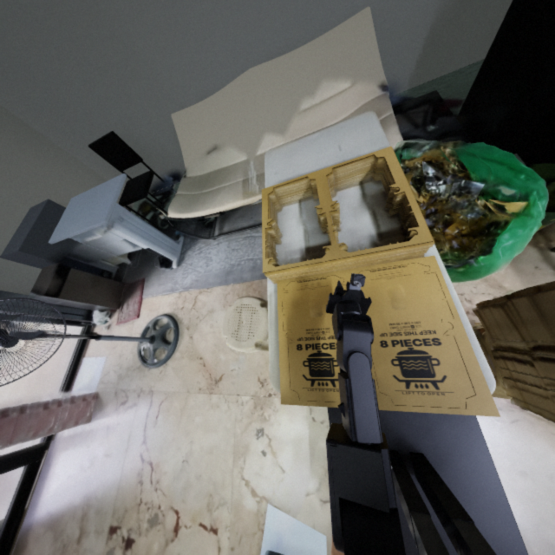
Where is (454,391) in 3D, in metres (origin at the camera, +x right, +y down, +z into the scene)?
(0.425, 0.273, 0.435)

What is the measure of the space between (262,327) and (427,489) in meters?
0.845

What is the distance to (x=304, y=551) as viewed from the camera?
0.948 metres

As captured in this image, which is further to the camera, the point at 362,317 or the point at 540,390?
the point at 540,390

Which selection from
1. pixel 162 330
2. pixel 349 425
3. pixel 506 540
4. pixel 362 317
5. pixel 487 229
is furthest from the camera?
pixel 162 330

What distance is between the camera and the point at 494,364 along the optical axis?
2.167 ft

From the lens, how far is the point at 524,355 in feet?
1.796

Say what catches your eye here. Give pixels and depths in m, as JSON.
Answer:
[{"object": "stand fan", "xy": [36, 332], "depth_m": 1.004}, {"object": "white sheet", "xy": [283, 531], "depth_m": 1.002}]

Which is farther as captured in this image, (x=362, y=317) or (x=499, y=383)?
(x=499, y=383)

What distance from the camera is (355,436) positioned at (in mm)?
321

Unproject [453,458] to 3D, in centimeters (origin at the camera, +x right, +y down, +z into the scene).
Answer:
(71.2, 73.4, 73.6)

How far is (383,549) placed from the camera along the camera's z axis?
0.268m

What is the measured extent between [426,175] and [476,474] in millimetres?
1305

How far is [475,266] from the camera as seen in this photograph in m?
0.790

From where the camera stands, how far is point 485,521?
65.9 centimetres

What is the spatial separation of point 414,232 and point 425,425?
0.858m

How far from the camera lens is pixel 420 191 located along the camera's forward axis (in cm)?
93.7

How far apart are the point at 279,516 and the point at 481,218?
6.322 ft
